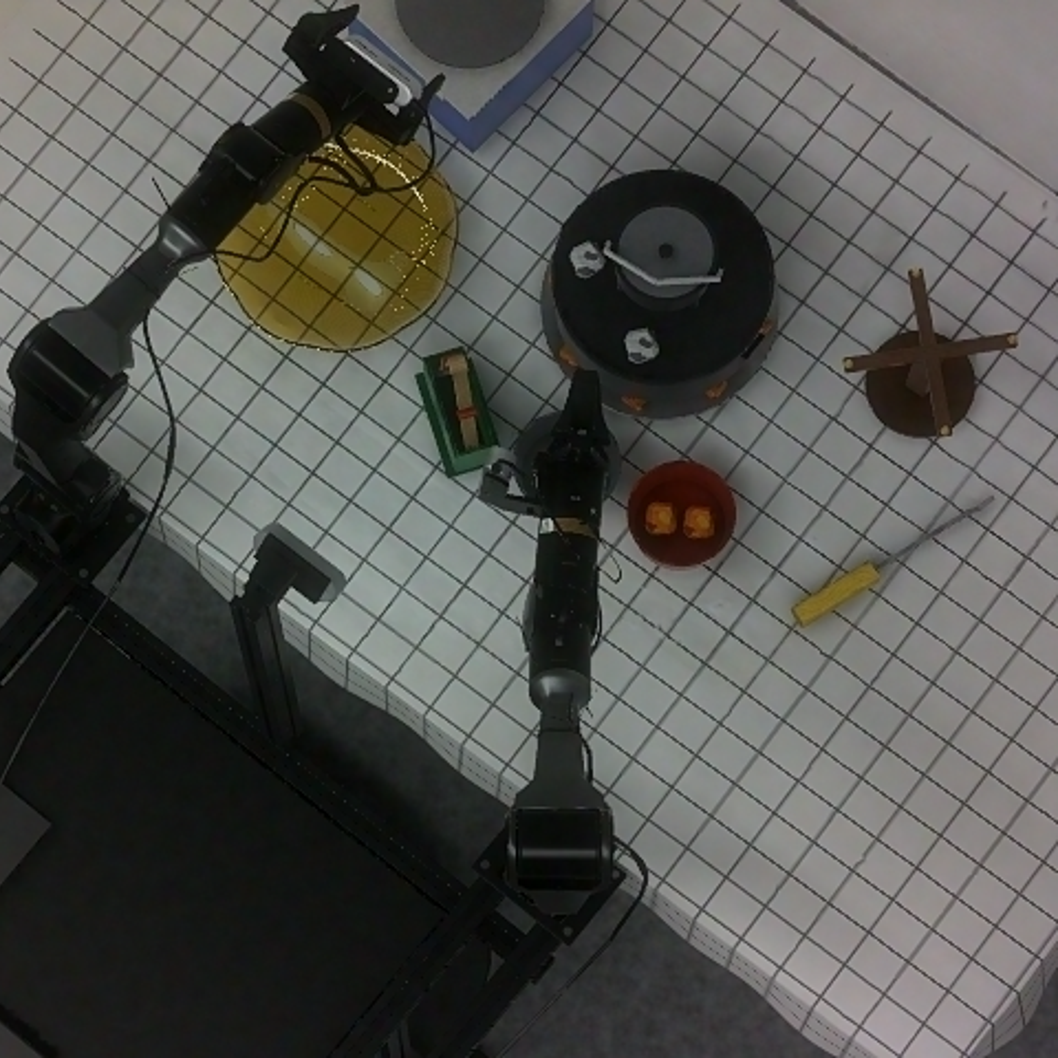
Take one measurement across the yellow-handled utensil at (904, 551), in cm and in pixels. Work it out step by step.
Actual span ≈ 23.4 cm
Edge pixels: (795, 618), (994, 497)
Span in pixels = sqrt((994 - 795)^2 + (618 - 497)^2) = 233 px
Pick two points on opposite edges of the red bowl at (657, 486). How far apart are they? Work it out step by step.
Actual span ≈ 11.1 cm
Edge pixels: (642, 553), (719, 476)
Span in pixels = sqrt((719 - 642)^2 + (553 - 476)^2) = 109 px
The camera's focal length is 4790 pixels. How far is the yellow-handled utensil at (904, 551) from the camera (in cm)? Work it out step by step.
Distance = focal length * actual span / span in pixels = 4790 * 23.4 / 233 = 481.1 cm
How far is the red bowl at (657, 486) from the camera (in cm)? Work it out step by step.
Distance = focal length * actual span / span in pixels = 4790 * 11.1 / 109 = 487.8 cm
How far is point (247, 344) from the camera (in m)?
4.829
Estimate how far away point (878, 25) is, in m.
4.792
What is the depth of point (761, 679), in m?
4.731
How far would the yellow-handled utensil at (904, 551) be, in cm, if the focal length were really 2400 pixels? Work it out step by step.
Distance = focal length * actual span / span in pixels = 2400 * 23.4 / 233 = 241.0 cm
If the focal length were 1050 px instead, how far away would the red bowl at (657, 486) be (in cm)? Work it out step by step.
Distance = focal length * actual span / span in pixels = 1050 * 11.1 / 109 = 106.9 cm
